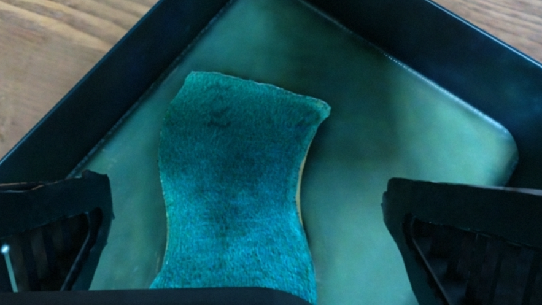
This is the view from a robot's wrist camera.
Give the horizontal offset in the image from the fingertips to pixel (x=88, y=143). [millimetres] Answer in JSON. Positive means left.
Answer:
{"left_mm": 78}
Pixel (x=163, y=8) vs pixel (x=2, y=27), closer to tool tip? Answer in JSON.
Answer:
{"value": "pixel (x=163, y=8)"}
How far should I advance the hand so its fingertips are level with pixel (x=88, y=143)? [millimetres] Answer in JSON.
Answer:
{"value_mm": 55}
